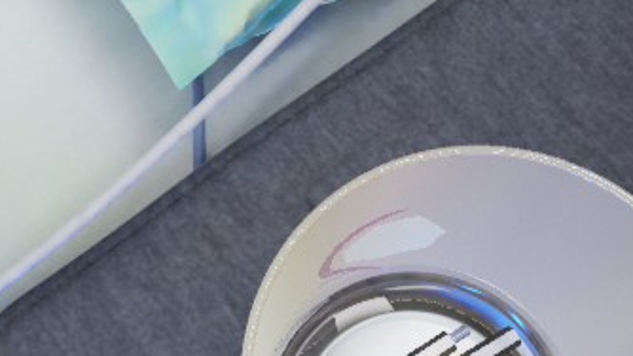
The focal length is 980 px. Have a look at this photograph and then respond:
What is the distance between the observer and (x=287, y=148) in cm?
25.4

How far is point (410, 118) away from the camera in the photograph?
25.9cm

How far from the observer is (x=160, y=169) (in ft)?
0.906

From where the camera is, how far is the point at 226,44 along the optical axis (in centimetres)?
25.3

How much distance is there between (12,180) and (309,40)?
0.313ft

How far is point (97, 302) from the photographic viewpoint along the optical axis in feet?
0.781

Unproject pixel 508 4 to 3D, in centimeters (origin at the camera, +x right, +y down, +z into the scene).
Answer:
(5.2, -4.7, 27.1)

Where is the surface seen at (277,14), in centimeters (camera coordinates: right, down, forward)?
(-1.1, -4.4, 26.4)

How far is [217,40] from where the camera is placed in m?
0.253

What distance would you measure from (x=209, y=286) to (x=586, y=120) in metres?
0.107

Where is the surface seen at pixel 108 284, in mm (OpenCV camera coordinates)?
(-52, 27, 240)

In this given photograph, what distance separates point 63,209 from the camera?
0.271 meters

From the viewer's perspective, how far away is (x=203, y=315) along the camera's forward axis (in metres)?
0.240

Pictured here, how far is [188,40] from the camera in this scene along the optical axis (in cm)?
25.6
